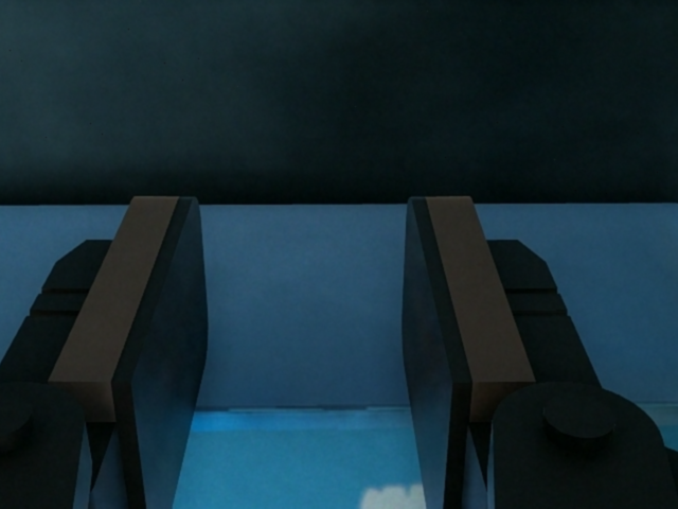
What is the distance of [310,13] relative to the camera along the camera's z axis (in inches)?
5.58

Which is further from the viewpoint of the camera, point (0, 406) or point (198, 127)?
point (198, 127)

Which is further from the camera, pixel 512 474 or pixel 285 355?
pixel 285 355

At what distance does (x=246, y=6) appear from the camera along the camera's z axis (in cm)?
14.1

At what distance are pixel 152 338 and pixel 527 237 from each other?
0.075m

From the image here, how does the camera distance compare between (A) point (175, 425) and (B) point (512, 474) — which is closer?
(B) point (512, 474)

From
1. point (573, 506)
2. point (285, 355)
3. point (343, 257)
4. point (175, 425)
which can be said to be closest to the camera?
point (573, 506)

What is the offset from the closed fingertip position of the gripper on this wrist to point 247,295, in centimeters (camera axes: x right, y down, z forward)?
(-0.8, 0.1, 2.2)

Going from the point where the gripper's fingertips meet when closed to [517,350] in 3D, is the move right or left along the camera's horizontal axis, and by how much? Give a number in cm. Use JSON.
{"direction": "right", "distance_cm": 1.9}

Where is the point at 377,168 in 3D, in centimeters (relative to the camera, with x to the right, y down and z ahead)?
(0.6, -1.4, 15.4)

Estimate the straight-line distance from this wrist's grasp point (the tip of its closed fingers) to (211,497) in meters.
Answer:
0.027

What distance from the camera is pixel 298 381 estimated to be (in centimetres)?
11.3

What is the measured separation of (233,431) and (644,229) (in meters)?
0.073

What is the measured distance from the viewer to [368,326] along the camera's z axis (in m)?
0.123

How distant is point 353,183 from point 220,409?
2.25 inches

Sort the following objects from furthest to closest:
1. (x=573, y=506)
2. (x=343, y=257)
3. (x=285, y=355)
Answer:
(x=343, y=257) > (x=285, y=355) > (x=573, y=506)

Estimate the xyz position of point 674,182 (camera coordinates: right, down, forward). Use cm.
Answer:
(5.4, -1.1, 15.5)

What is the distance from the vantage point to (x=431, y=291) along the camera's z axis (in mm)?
88

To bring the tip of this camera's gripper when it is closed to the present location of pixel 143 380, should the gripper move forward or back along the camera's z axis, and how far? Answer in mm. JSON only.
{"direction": "back", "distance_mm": 27}

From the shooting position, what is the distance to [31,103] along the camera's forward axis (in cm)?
14.8

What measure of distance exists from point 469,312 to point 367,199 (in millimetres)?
73

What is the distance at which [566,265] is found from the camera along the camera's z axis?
0.136m

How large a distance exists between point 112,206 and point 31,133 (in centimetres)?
1.7

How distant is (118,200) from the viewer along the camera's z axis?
156mm

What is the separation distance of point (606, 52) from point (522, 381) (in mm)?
84

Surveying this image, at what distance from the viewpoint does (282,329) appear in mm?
122

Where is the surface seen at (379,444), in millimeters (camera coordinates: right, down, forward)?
(5, 22, 110)
